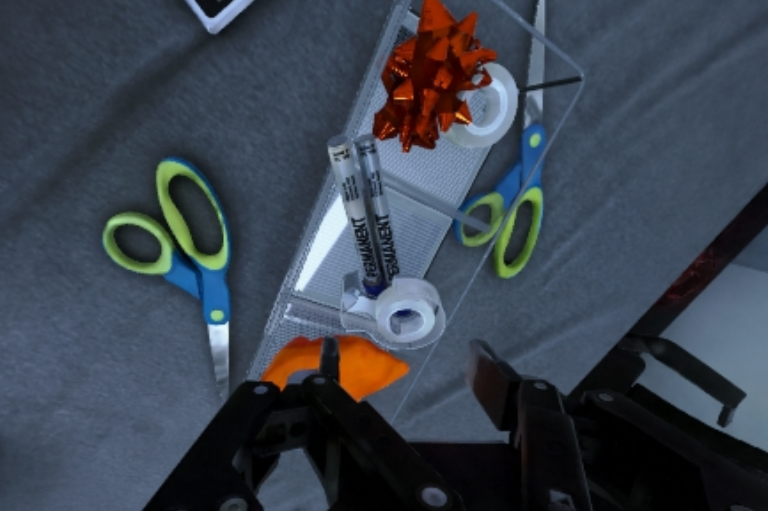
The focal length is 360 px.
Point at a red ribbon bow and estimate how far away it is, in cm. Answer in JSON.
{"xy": [442, 47], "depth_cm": 18.8}
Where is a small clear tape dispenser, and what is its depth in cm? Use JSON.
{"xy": [392, 329], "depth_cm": 27.6}
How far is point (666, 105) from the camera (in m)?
0.314
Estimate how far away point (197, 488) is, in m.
0.075
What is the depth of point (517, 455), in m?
0.093
